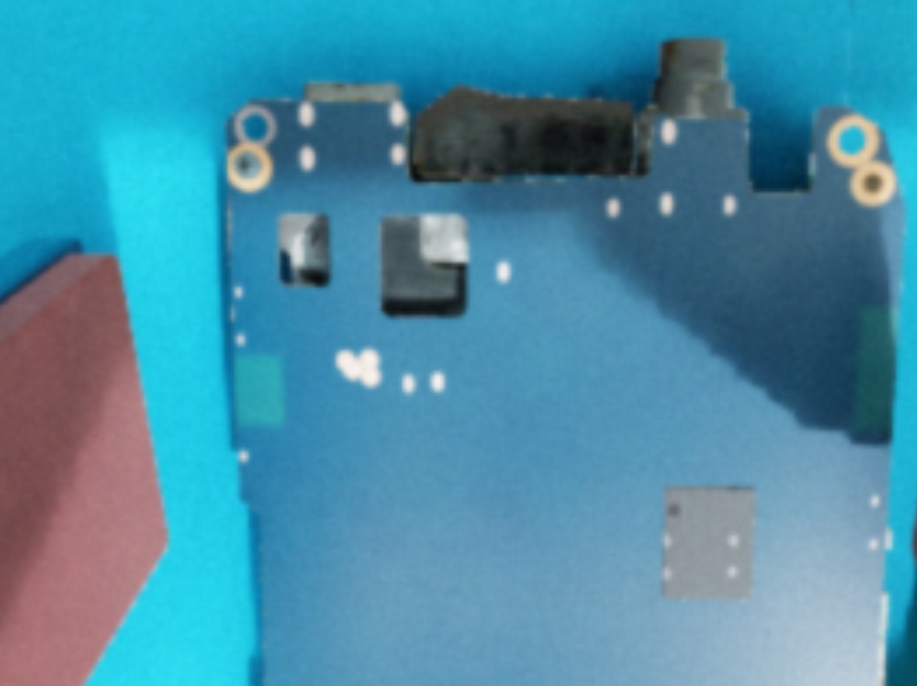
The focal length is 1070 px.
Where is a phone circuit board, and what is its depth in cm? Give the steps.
Position in the image: (509, 554)
Endpoints: (262, 554), (884, 554)
Span in the image = 884 - 262 = 622 px
True span ≈ 5.3 cm
Depth = focal length · true span / span in the image = 1070 · 5.3 / 622 = 9.1 cm
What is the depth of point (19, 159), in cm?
9.6
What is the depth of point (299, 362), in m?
0.090
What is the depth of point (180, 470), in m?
0.098
